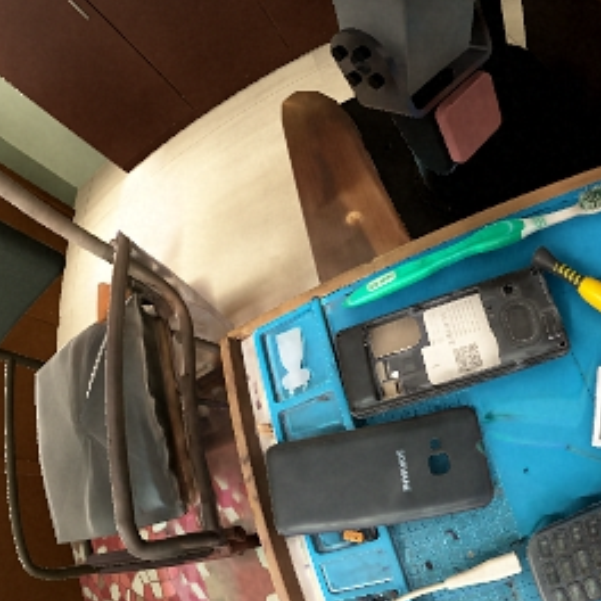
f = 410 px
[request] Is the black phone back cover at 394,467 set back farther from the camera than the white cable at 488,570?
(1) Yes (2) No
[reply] 1
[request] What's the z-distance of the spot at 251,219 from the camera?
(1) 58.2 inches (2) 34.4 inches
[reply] 1
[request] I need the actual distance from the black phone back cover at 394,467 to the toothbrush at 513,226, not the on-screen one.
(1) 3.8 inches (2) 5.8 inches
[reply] 2
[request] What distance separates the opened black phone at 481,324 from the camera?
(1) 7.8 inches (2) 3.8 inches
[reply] 1
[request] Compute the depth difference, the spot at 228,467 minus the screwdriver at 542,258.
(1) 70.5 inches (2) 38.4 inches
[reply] 2
